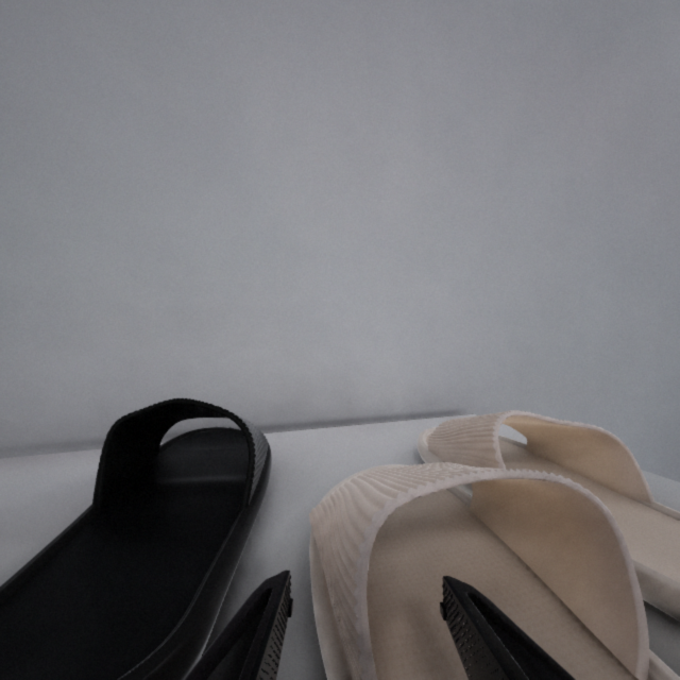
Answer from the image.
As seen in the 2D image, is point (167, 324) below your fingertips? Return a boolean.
False.
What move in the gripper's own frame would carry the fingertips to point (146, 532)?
The TCP reaches point (146, 532) after a tool-frame translation of 106 millimetres to the left, 18 millimetres down and 77 millimetres forward.
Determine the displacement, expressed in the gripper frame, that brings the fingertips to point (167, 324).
I'd say 190 millimetres to the left, 118 millimetres up and 236 millimetres forward.
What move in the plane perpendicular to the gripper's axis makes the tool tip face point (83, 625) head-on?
Approximately 94 millimetres to the left and 24 millimetres down.
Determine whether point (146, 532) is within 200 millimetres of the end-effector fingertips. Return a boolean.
True
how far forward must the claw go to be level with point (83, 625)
23 millimetres from the fingertips.
